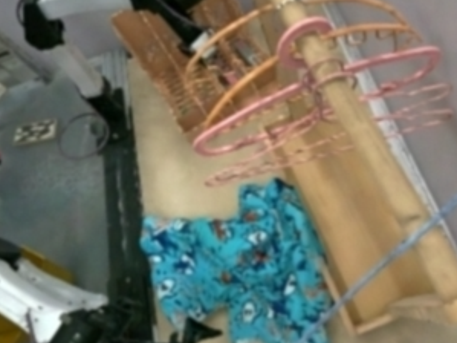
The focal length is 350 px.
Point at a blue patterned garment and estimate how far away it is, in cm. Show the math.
Pixel: (196, 261)
Endpoints: (162, 310), (325, 256)
Apparent size = √((325 - 162)² + (310 - 256)²) = 172 px
True size ≈ 40.4 cm
Depth = focal length × true size / apparent size = 350 × 40.4 / 172 = 82.2 cm
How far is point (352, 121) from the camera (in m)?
0.360
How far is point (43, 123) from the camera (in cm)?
119.1
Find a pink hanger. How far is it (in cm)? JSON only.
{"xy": [208, 133], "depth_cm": 54.1}
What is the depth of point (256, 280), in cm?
83.0
